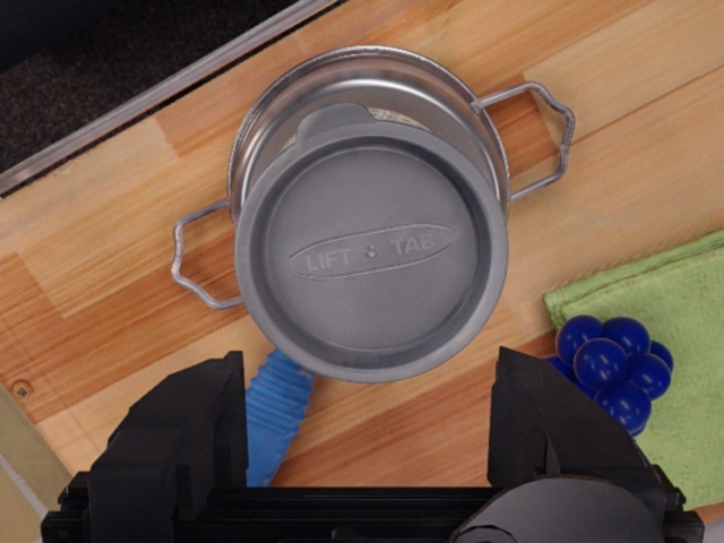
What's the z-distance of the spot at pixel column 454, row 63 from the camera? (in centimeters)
Around 25.2 centimeters.
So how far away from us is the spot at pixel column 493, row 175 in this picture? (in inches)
Estimated at 9.2 inches.
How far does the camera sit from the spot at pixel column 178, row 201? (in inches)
About 10.4 inches from the camera.
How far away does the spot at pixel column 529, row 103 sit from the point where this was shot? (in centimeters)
Around 25.7 centimeters.
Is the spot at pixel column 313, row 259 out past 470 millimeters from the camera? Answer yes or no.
No
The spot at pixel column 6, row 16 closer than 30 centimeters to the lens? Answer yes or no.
No
